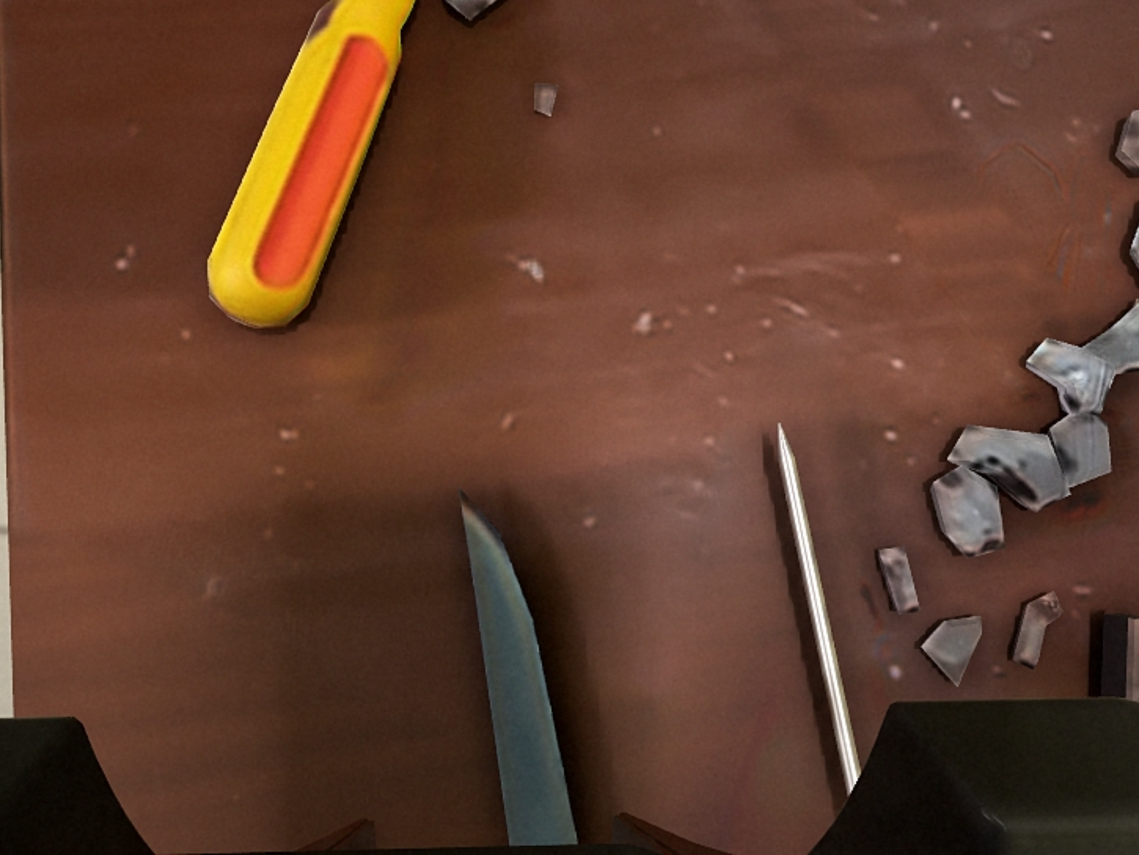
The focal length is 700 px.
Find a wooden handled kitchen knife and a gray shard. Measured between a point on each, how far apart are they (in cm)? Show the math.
Wooden handled kitchen knife: at (525, 805), depth ≈ 18.9 cm
Gray shard: at (979, 447), depth ≈ 21.1 cm
Gap in the image plane ≈ 16.7 cm
Depth gap = 21.1 - 18.9 = 2.2 cm
Total distance = √(gap in the image plane² + depth gap²) = √(16.7² + 2.2²) = 16.8 cm
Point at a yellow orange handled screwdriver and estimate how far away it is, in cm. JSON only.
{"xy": [303, 219], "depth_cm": 19.8}
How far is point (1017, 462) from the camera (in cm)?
21.0
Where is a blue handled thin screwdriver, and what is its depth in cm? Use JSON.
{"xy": [833, 700], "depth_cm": 19.1}
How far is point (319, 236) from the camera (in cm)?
20.3
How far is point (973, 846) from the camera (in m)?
0.042
